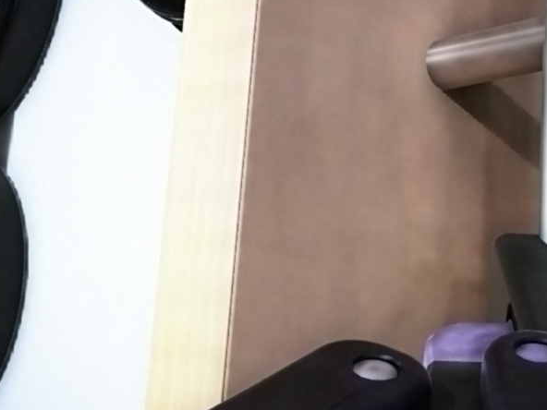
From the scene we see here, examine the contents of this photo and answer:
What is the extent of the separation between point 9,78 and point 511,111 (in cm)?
22.3

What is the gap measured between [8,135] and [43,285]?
0.210ft

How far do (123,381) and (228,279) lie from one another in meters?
0.17

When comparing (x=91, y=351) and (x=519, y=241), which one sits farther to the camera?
(x=91, y=351)

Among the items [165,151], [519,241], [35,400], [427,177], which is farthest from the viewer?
[35,400]

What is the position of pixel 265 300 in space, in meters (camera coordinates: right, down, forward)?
(-0.001, 0.013, 0.159)

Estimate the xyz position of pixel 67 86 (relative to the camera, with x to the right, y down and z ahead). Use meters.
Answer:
(-0.067, -0.039, 0.367)

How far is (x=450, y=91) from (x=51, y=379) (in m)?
0.19

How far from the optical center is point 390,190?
17.8cm

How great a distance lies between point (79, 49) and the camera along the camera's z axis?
0.37m

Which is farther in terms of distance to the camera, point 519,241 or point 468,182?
point 468,182

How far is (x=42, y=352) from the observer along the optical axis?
349mm

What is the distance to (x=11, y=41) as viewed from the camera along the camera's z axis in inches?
14.67

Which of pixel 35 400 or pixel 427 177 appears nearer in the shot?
pixel 427 177

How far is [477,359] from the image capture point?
0.442ft

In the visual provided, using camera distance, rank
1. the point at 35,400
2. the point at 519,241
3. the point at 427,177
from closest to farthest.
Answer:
the point at 519,241 < the point at 427,177 < the point at 35,400

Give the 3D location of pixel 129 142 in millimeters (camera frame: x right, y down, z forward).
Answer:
(-42, -18, 334)

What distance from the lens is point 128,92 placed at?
33.9 cm

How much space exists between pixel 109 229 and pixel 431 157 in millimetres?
166

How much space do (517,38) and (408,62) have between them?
1.9 centimetres

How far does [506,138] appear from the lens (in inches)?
7.87

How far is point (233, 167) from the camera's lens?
159 mm

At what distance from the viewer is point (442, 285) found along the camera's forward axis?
185 mm
